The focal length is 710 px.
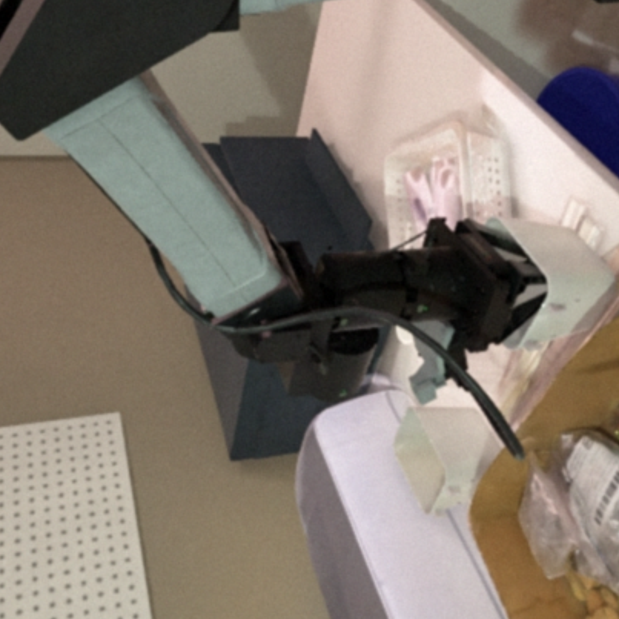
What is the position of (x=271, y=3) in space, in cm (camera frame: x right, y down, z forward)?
(-1.7, -13.7, 30.9)

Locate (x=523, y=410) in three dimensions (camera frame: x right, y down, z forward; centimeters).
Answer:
(20.9, 9.8, 69.0)

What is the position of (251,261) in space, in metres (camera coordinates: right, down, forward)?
(-0.035, -0.029, 0.430)

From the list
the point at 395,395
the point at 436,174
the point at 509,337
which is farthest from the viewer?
the point at 395,395

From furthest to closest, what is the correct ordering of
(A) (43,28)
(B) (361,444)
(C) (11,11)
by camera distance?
(B) (361,444) > (C) (11,11) > (A) (43,28)

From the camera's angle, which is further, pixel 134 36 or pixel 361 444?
pixel 361 444

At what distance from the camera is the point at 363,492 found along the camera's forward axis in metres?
0.772

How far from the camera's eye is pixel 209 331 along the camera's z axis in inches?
44.57

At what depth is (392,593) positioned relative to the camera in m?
0.699

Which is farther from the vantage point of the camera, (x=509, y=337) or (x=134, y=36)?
(x=509, y=337)

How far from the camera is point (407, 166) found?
79.6 cm

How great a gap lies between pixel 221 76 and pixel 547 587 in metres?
1.244

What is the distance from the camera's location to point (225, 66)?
1.522m

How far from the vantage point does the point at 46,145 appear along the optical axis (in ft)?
5.000

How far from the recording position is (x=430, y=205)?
30.25 inches

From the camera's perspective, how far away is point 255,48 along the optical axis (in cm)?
151.3

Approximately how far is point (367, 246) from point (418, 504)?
1.163ft

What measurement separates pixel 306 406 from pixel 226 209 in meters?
0.633

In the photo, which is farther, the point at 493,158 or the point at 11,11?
the point at 493,158

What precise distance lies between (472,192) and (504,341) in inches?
6.24

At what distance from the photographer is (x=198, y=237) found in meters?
0.408

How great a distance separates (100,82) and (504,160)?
47.2 centimetres

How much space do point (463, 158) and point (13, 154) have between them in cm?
118.5
